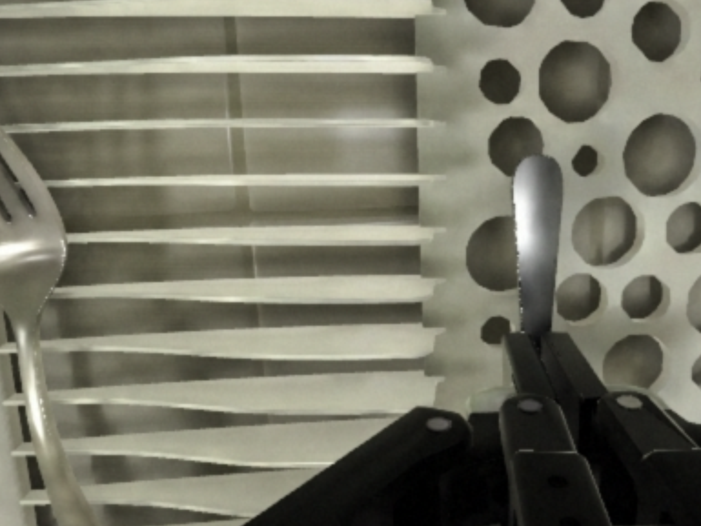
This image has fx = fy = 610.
distance between the fork near [20, 297] and the surface at [470, 146] - 13 centimeters.
distance from the surface at [279, 483] to the surface at [663, 304] - 13 centimeters.
sensor-to-fork near [20, 297] distance - 17 centimeters.
